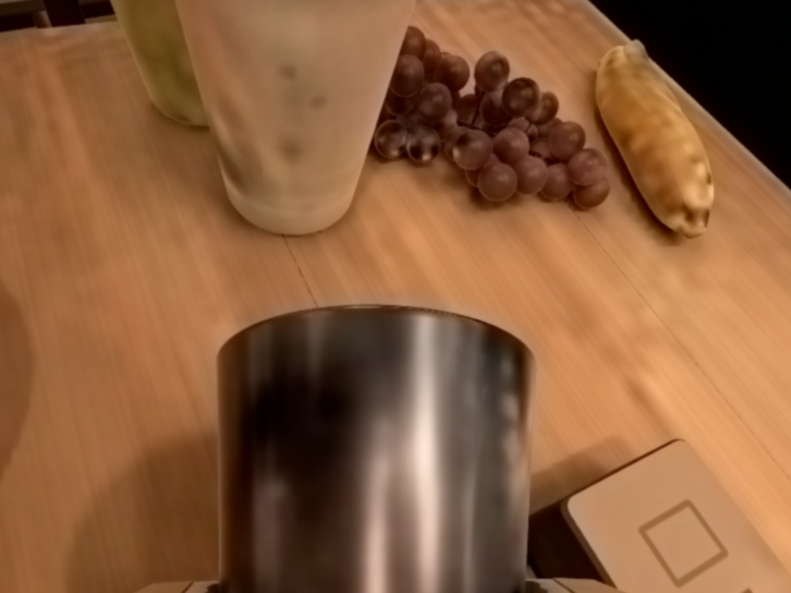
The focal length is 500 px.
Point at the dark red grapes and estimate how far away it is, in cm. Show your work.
Position in the image: (429, 118)
Edges: (480, 192), (519, 77)
Apparent size = √((519 − 480)² + (192 − 77)²) = 121 px
Actual size ≈ 5.5 cm
Distance = focal length × actual size ÷ apparent size = 500 × 5.5 ÷ 121 = 22.7 cm
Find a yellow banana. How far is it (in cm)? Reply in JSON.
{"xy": [676, 181], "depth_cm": 24.6}
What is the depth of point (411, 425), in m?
0.083
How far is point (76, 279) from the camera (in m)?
0.204
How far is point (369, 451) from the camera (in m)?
0.082
